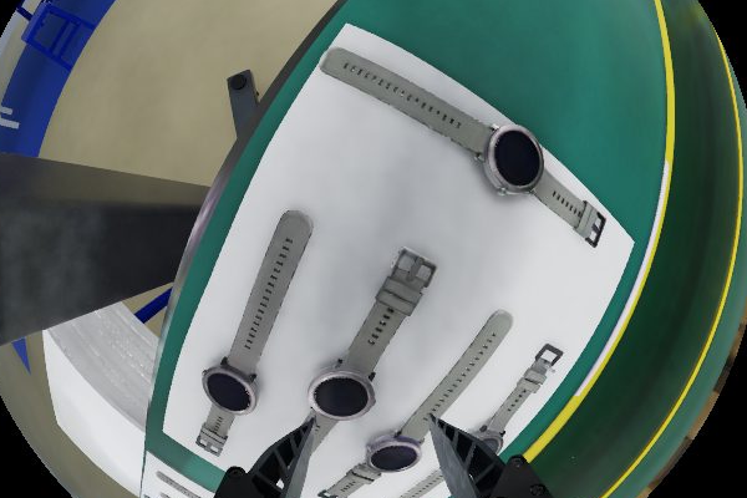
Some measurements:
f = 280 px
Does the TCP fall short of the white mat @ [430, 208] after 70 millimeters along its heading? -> nope
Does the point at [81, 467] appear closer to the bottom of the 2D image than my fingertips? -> yep
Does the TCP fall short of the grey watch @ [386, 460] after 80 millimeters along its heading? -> nope
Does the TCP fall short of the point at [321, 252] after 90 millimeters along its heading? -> nope
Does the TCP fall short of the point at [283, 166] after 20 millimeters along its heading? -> yep
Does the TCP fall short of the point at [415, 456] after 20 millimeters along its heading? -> yep
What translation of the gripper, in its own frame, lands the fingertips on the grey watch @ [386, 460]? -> right: 1.5 centimeters, down: 9.0 centimeters and forward: 3.5 centimeters
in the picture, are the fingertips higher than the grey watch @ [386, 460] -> yep
